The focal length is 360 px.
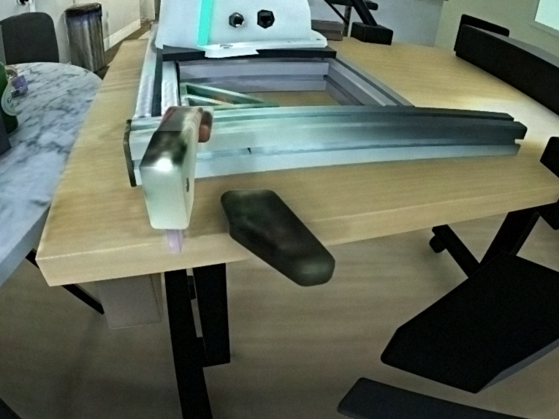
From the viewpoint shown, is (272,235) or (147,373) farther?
(147,373)

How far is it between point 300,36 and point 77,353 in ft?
3.381

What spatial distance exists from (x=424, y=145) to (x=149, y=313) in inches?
10.66

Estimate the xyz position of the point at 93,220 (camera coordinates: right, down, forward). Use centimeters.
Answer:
(-12.3, 0.7, 21.7)

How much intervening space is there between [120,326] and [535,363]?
4.369 feet

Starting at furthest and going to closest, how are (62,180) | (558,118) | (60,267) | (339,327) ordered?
(339,327) → (558,118) → (62,180) → (60,267)

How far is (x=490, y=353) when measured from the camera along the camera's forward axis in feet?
0.832

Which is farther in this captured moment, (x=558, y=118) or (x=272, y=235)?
(x=558, y=118)

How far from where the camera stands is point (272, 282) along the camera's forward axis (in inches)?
47.51

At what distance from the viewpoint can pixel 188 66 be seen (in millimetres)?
367

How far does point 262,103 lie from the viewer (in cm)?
28.5

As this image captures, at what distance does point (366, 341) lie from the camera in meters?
1.043

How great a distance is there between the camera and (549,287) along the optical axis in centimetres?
31.5

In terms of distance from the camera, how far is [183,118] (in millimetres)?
204

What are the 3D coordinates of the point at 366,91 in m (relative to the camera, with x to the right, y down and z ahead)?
(0.087, -0.119, 0.342)

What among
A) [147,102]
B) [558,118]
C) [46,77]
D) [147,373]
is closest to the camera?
[147,102]

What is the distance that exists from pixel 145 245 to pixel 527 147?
45.4 centimetres

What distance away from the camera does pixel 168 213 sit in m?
0.172

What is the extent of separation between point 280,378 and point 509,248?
0.807 meters

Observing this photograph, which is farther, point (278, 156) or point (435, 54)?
point (435, 54)

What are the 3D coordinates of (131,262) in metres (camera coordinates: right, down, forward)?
(-0.092, 0.032, 0.210)

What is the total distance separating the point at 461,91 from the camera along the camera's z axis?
0.536 m

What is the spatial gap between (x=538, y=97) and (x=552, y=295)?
492 millimetres
